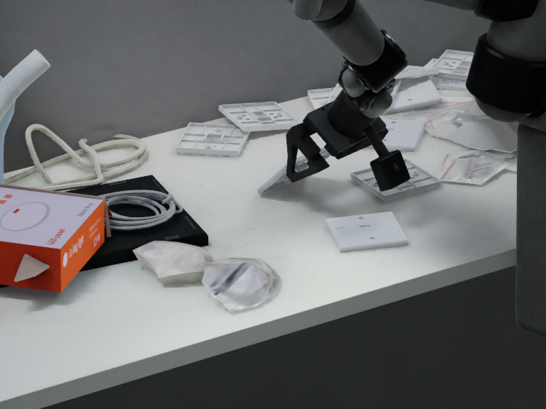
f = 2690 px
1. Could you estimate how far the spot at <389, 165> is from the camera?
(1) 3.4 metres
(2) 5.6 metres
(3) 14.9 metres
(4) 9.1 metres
(1) 3.4 metres
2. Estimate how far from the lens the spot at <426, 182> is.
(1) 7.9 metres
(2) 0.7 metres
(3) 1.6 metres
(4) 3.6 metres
(4) 3.6 metres
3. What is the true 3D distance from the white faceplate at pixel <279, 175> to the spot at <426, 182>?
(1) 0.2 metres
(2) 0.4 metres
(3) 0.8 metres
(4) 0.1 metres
(1) 0.2 metres
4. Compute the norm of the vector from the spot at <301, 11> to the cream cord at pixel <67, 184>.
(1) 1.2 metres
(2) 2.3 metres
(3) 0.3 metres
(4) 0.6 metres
(4) 0.6 metres
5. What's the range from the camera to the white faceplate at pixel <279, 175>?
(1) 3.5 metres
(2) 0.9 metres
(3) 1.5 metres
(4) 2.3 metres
(1) 3.5 metres
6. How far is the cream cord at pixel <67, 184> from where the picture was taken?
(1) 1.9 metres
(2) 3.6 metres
(2) 3.6 metres
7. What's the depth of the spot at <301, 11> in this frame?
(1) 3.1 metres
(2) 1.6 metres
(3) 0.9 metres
(1) 3.1 metres
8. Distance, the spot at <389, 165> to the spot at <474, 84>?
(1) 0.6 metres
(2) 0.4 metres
(2) 0.4 metres
